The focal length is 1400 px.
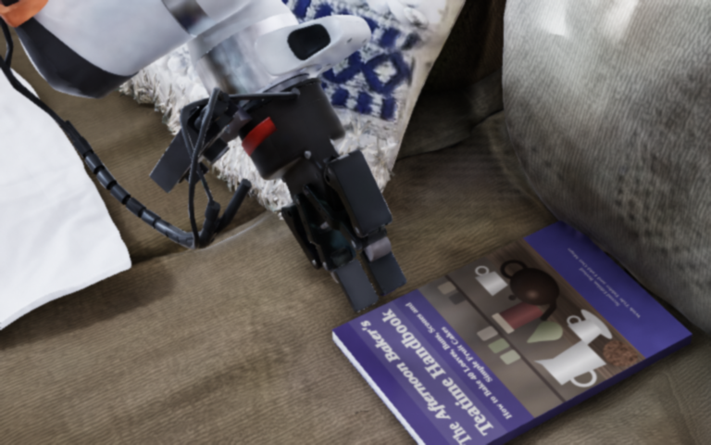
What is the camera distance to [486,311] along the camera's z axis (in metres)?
1.088

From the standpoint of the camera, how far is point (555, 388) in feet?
3.375

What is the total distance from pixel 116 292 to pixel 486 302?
309 millimetres

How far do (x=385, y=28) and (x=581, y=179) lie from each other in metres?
0.198

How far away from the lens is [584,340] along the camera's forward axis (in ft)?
3.483

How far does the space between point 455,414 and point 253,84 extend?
0.285 m

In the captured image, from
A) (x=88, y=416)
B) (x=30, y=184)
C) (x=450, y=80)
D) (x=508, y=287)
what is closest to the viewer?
(x=88, y=416)

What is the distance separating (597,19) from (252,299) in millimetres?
348

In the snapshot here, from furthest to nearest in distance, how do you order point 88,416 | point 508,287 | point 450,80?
point 450,80
point 508,287
point 88,416

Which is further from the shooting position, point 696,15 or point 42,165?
point 42,165

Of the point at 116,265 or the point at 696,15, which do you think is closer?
the point at 696,15

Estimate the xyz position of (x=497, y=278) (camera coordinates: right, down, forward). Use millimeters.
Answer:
(113, 45, 1113)

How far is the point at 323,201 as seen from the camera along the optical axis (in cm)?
104.8

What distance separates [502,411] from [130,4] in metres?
0.392

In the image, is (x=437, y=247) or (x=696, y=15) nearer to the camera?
(x=696, y=15)

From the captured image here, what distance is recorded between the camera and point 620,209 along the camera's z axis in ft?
3.478

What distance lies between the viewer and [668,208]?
101.9cm

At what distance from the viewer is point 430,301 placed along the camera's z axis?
3.601ft

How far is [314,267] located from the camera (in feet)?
3.685

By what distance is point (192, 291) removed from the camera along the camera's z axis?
1142 millimetres

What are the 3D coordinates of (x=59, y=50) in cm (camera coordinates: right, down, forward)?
(-20.6, -12.0, 97.3)

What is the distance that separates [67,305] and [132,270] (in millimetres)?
64

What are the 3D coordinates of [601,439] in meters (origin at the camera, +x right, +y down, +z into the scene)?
(0.177, 0.156, 1.006)
